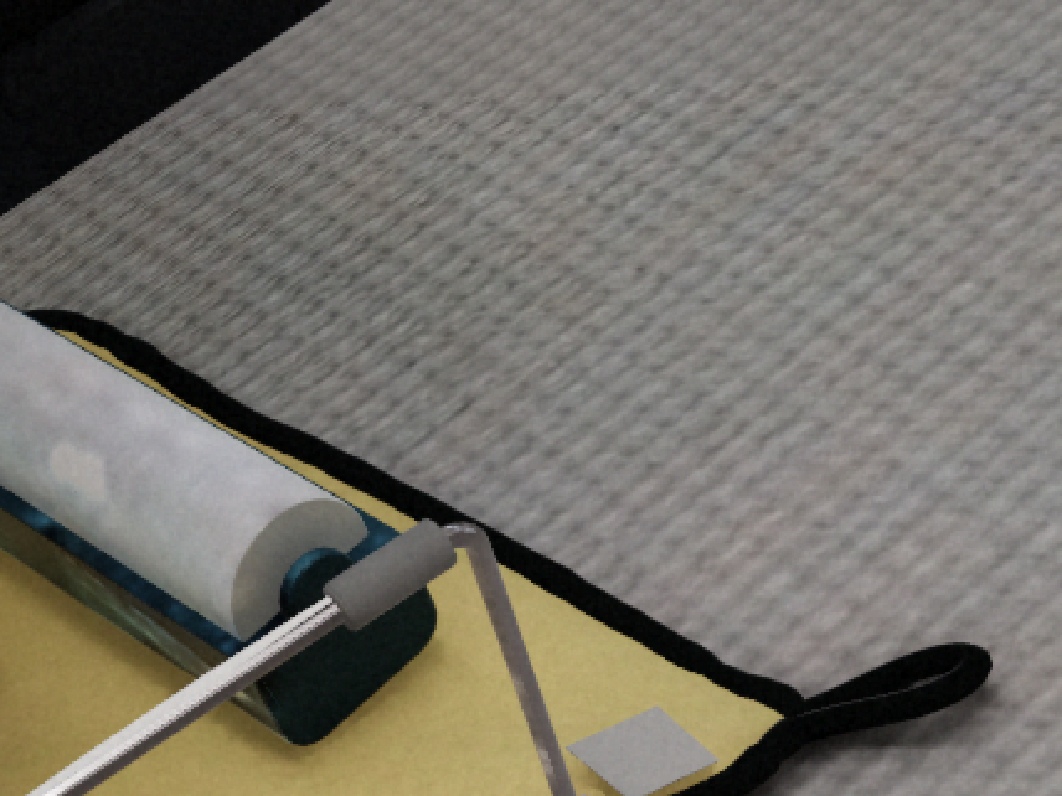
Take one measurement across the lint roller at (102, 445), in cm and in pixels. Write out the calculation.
Actual size ~ 3.5 cm
Edge pixels: (58, 522), (140, 382)
Size in pixels = sqrt((140 - 58)**2 + (522 - 382)**2) = 162 px
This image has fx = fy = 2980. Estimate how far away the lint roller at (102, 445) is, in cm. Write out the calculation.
Distance from the camera = focal length * actual size / size in pixels = 2980 * 3.5 / 162 = 64.4 cm
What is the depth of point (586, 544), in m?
0.65
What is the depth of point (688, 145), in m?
0.74
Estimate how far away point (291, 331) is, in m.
0.73
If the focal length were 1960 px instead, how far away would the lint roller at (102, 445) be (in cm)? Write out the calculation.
Distance from the camera = focal length * actual size / size in pixels = 1960 * 3.5 / 162 = 42.3 cm
